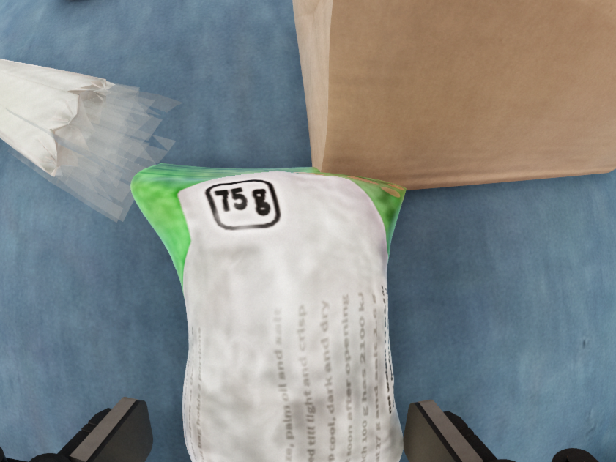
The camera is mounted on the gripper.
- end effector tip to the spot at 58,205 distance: 14.4 cm
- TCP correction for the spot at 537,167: right by 12.6 cm / up by 9.1 cm
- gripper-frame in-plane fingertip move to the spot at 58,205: left by 11.4 cm / up by 7.3 cm
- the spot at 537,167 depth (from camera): 12.8 cm
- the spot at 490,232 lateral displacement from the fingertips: right by 10.3 cm
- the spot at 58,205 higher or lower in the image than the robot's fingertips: higher
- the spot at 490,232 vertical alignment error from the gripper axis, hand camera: up by 6.0 cm
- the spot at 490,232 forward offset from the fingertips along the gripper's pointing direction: 4.4 cm
